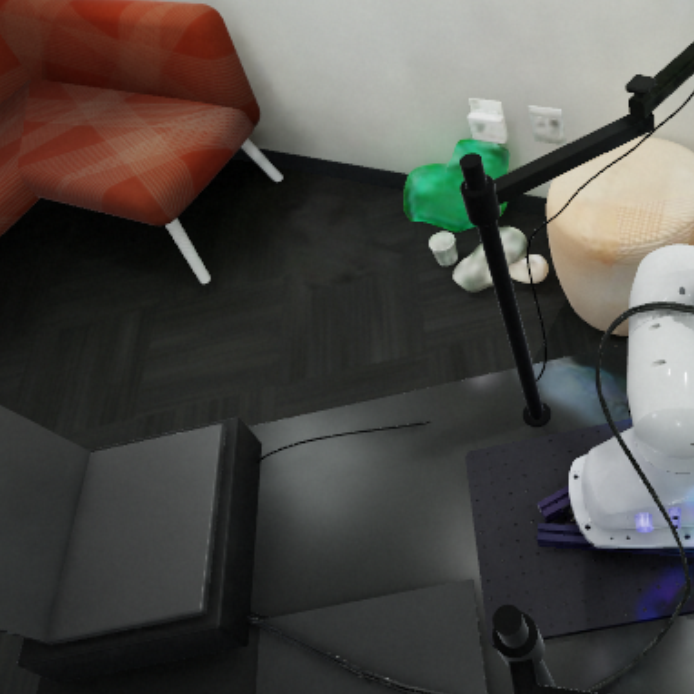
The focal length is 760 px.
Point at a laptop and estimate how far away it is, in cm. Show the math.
Location: (17, 538)
Edges: (40, 642), (68, 439)
Span in the image = sqrt((68 - 40)^2 + (642 - 439)^2) = 205 px
True span: about 31.0 cm
Depth = focal length * true span / span in the image = 760 * 31.0 / 205 = 114.9 cm
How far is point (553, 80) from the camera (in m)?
2.18
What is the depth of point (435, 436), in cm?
126.6
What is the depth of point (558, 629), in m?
1.02
